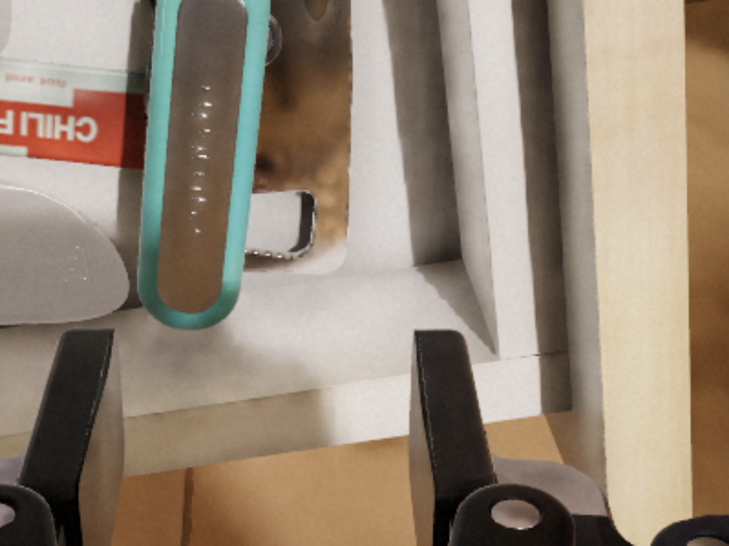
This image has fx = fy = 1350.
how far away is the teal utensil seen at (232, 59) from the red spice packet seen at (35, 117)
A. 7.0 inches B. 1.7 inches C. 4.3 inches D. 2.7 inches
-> D. 2.7 inches
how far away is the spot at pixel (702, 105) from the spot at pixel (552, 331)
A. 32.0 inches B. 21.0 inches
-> B. 21.0 inches
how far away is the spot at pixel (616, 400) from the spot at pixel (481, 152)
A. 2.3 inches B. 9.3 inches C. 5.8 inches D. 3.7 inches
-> A. 2.3 inches
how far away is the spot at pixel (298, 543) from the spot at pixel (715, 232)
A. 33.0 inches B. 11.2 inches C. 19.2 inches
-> B. 11.2 inches
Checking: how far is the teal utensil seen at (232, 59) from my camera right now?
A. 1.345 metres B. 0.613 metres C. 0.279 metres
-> C. 0.279 metres
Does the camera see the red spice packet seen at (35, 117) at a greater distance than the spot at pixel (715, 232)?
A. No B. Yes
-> A. No
